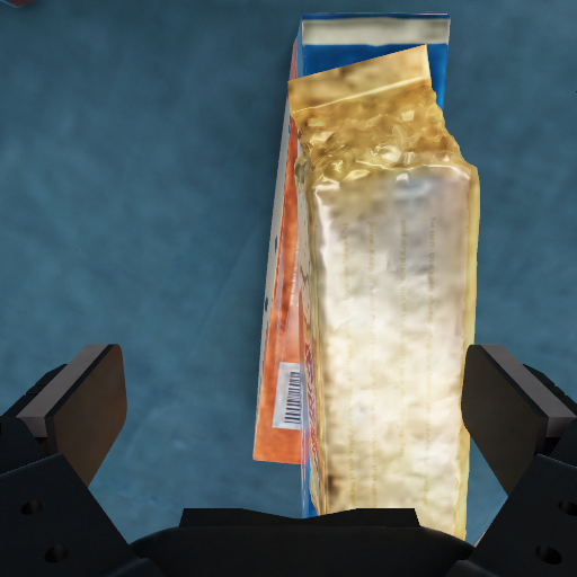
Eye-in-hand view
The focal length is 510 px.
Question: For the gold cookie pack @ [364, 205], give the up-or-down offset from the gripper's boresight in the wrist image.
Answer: 0.039 metres up

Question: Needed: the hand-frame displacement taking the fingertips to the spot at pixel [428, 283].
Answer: 0.044 metres to the right / 0.014 metres up / 0.035 metres forward

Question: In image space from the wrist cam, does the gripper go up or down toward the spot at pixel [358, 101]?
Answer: up

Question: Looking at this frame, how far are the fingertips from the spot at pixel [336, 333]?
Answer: 0.038 metres

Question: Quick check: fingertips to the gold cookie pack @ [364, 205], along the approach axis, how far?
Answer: 0.035 metres

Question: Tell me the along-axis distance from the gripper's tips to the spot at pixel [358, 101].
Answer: 0.052 metres

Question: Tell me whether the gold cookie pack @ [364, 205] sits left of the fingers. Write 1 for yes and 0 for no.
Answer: 0

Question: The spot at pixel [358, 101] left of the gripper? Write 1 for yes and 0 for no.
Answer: 0

